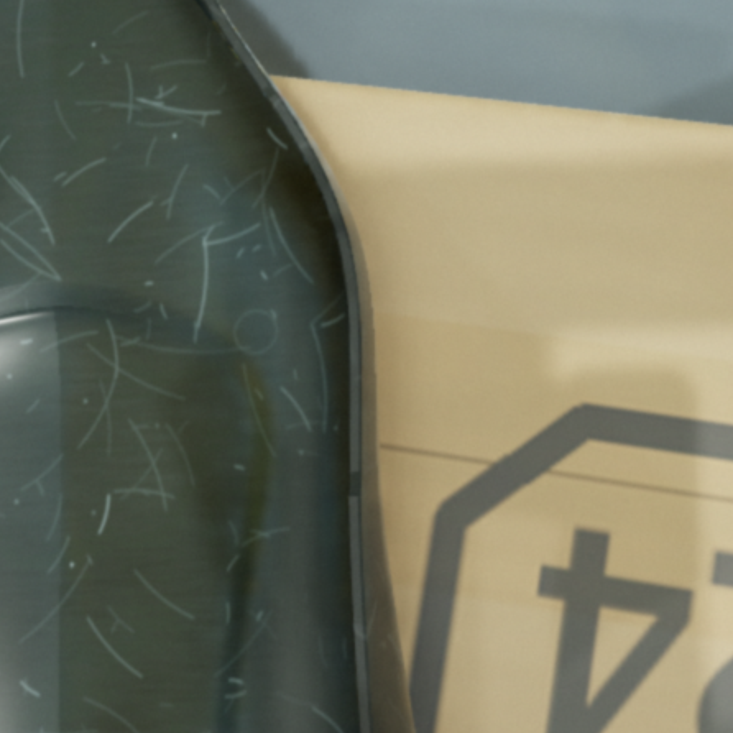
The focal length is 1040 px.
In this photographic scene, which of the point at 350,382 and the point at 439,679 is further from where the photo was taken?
the point at 439,679

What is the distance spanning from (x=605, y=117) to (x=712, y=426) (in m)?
0.063

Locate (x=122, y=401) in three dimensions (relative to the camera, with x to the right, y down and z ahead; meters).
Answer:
(-0.046, 0.007, 0.200)

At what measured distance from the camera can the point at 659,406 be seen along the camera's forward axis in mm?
191

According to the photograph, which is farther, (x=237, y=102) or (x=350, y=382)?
(x=237, y=102)

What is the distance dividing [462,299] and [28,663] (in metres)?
0.105

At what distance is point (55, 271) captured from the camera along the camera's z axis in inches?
7.85

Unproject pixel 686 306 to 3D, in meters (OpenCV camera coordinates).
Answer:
(0.060, -0.011, 0.192)

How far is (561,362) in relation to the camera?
19.5cm

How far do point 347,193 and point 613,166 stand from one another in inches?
2.05

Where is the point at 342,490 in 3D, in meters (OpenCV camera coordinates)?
(-0.004, 0.022, 0.183)

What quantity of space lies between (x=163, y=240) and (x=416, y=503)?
0.068 m

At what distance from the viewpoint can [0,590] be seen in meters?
0.198

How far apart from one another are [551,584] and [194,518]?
6.7 cm

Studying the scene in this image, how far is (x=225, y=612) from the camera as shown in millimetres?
187

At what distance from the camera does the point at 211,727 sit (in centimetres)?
18.5

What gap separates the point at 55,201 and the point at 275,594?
8.5 cm

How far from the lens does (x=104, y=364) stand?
0.660 feet

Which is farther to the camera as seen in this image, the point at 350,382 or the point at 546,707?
the point at 546,707

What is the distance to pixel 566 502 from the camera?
19.2 cm

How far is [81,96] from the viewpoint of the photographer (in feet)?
0.672
